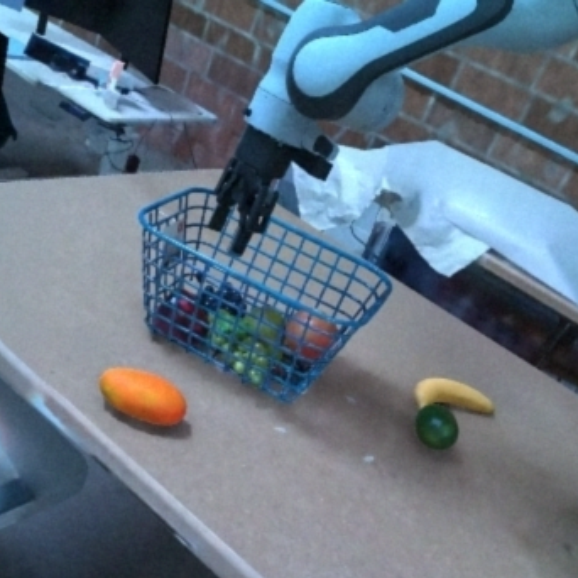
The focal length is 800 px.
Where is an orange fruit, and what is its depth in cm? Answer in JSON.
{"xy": [151, 389], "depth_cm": 95.6}
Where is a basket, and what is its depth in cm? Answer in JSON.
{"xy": [169, 240], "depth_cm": 102.8}
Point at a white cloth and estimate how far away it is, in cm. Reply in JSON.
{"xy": [528, 230], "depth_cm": 236.8}
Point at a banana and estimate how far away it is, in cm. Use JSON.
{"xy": [457, 391], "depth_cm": 127.2}
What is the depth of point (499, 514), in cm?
107.2
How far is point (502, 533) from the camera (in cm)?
103.9
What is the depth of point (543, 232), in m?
2.406
